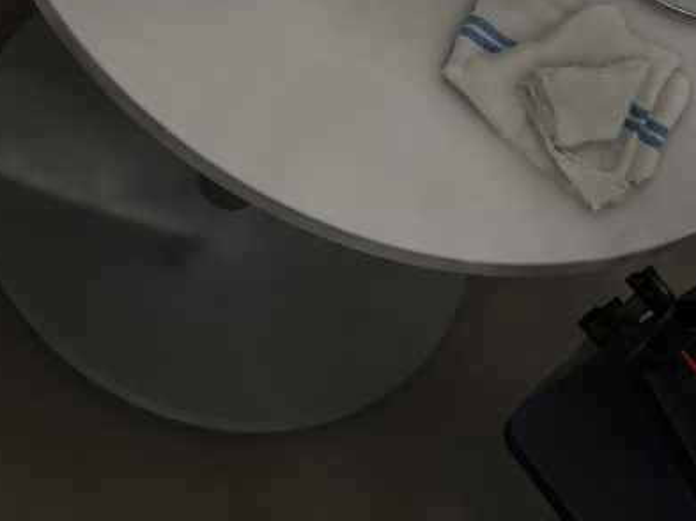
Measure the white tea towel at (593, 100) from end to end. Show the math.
Actual size ≈ 21.4 cm
Edge pixels: (476, 3), (658, 153)
Size in pixels = √((658 − 476)² + (153 − 3)²) = 236 px
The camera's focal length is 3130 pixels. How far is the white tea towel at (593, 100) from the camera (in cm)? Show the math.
Depth = focal length × actual size / size in pixels = 3130 × 21.4 / 236 = 283.8 cm
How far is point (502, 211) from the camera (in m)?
2.766
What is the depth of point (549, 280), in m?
3.657
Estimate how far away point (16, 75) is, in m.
3.553
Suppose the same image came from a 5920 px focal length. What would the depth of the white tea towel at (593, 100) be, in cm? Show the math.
Depth = focal length × actual size / size in pixels = 5920 × 21.4 / 236 = 536.8 cm
